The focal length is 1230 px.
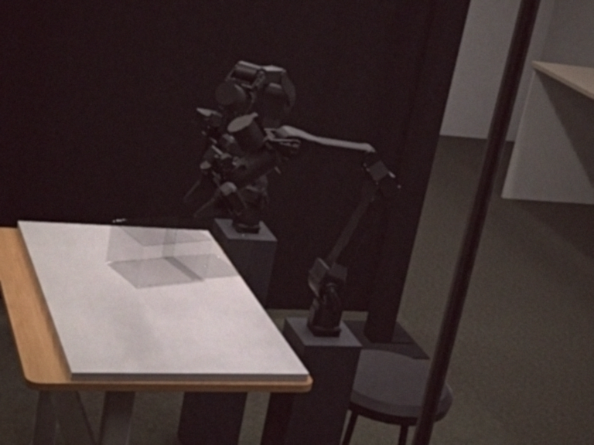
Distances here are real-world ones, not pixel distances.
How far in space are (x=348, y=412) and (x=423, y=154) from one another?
3.073 ft

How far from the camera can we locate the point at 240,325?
2.773 m

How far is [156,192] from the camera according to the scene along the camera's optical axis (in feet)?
13.705

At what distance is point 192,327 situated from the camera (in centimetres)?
271.5

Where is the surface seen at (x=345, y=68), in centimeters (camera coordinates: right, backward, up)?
(16.6, -424.1, 53.1)

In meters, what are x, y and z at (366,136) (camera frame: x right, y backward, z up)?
(0.247, -4.347, 0.304)

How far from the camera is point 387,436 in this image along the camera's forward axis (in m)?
3.860

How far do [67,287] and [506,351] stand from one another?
7.581ft

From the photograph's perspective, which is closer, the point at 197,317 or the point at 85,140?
the point at 197,317

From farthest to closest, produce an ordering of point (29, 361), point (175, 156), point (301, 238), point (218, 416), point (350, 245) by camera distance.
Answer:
1. point (301, 238)
2. point (175, 156)
3. point (218, 416)
4. point (350, 245)
5. point (29, 361)

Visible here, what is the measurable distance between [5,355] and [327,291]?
1.544 m

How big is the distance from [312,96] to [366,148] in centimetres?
157.6

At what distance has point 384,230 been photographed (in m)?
4.526

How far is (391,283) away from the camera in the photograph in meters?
4.417

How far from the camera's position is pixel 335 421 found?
9.354ft

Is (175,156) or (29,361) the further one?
(175,156)

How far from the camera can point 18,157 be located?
13.109 ft
